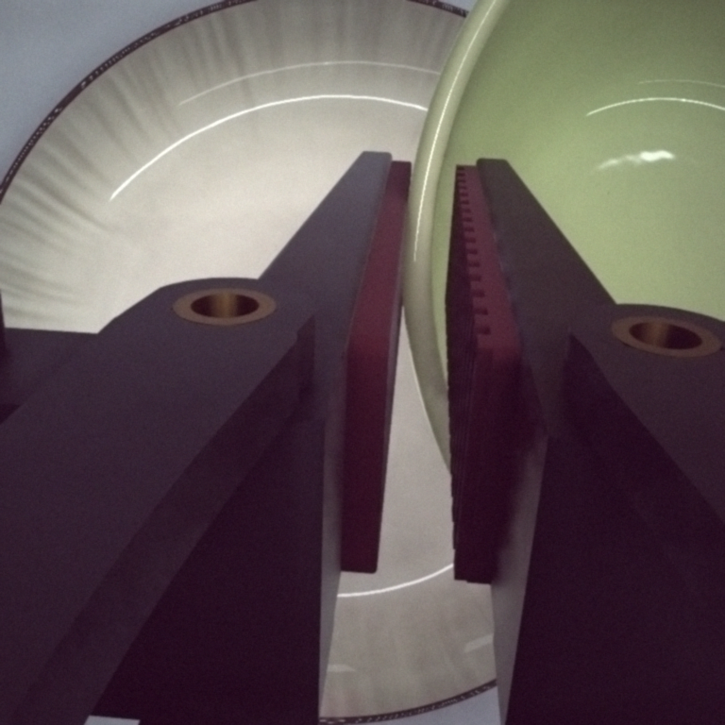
distance from camera to point (158, 163) = 21.4 centimetres
point (658, 441) distance to camera = 3.6 centimetres
spatial distance point (378, 211) to point (658, 441) = 6.1 centimetres
extra camera distance point (313, 144) compared to point (378, 211) = 13.2 centimetres
closest between point (297, 137) and point (680, 508) = point (680, 508)
point (160, 454) distance to camera = 3.3 centimetres
